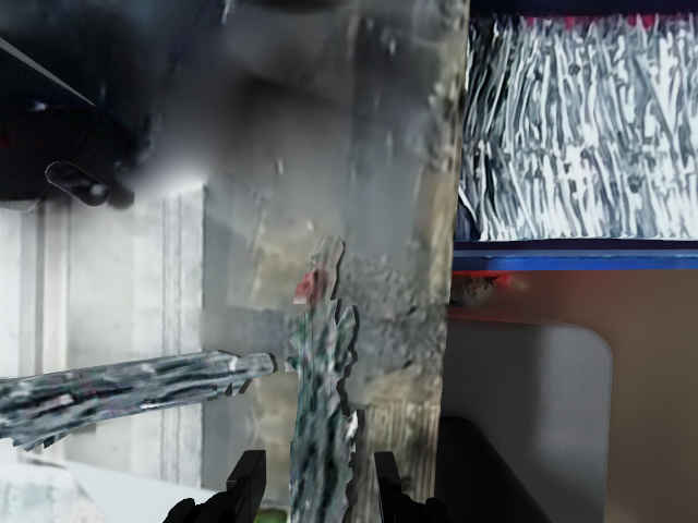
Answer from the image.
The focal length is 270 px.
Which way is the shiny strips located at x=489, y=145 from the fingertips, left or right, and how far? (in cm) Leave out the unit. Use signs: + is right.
+14

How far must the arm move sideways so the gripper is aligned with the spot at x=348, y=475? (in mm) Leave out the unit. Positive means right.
+12

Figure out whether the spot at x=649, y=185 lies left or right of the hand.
right

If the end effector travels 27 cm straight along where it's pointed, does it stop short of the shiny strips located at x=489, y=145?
no

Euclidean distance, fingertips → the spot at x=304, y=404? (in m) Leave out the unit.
0.03

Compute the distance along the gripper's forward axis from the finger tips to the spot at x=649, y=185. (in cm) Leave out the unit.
14

